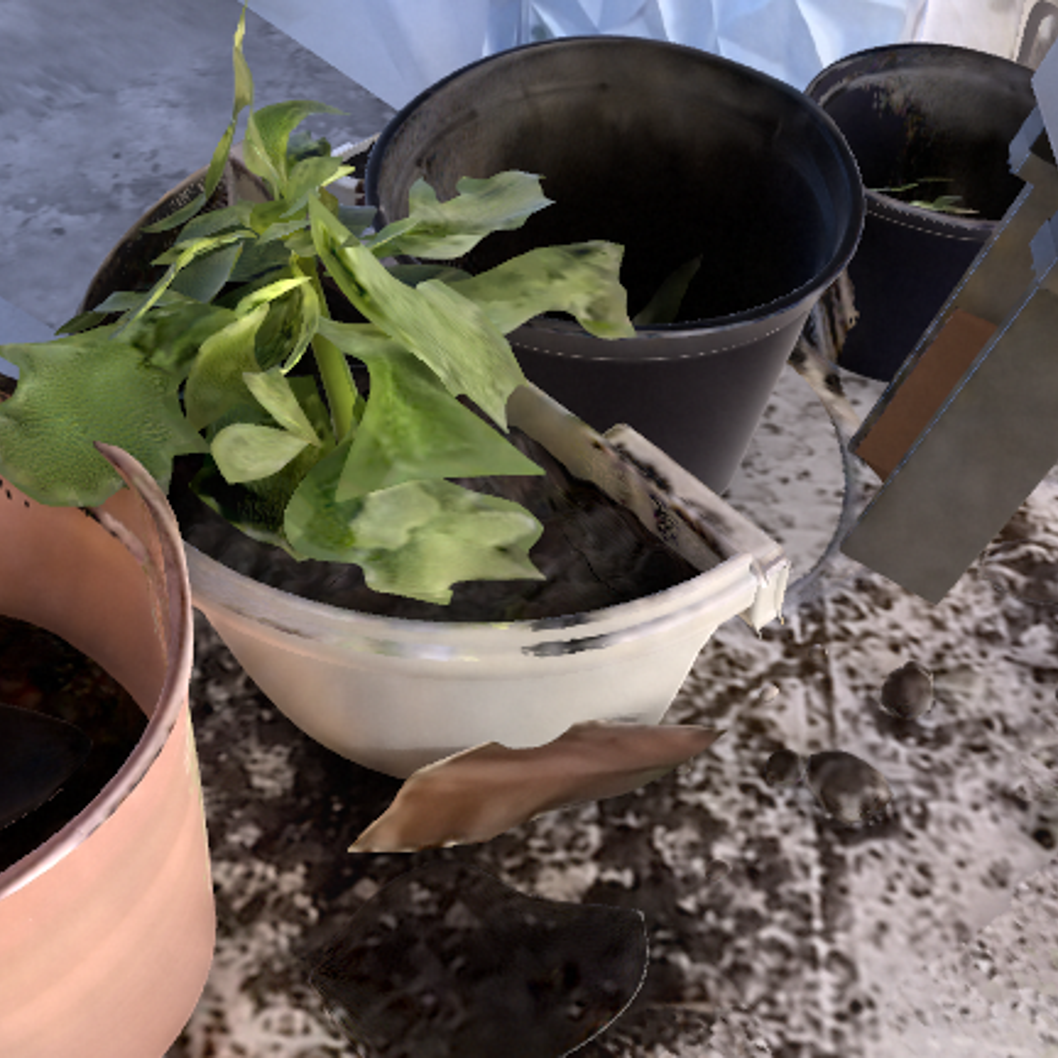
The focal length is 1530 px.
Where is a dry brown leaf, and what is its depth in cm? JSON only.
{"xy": [429, 811], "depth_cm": 40.9}
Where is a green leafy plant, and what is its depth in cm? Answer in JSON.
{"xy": [297, 483], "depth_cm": 33.5}
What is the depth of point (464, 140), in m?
0.486
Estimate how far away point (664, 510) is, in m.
0.366
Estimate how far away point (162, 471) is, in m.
0.328
